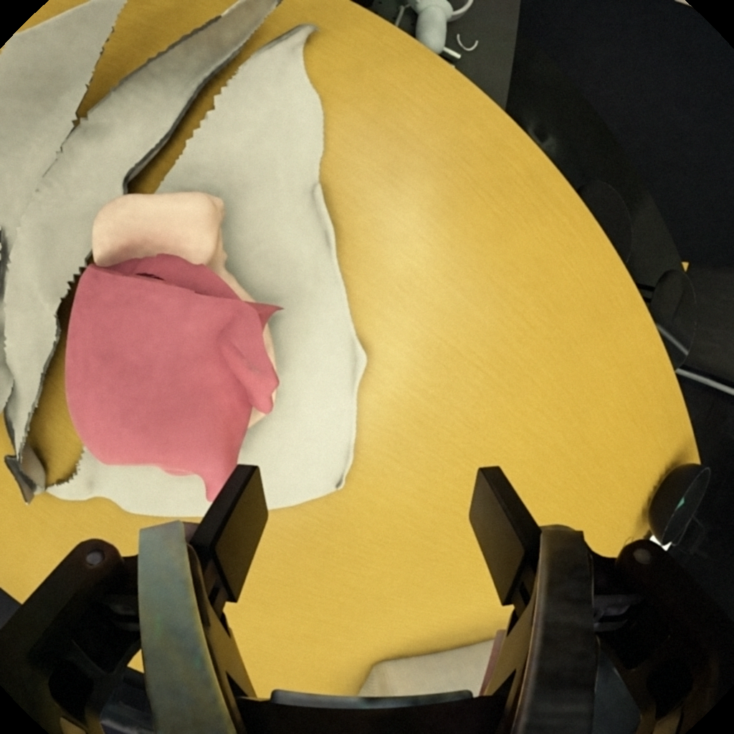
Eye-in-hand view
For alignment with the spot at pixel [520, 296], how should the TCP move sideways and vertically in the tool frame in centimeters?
13.1 cm to the right and 5.2 cm up
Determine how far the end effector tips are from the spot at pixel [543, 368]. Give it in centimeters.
roughly 25.0 cm
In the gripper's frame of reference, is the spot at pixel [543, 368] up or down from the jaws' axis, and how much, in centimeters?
1.4 cm down
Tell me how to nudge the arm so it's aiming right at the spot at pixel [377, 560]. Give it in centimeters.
1.0 cm to the right and 21.1 cm down
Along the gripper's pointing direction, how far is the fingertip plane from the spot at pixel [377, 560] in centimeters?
roughly 15.0 cm
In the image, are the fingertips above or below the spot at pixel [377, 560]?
above
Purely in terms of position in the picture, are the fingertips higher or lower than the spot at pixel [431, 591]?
higher
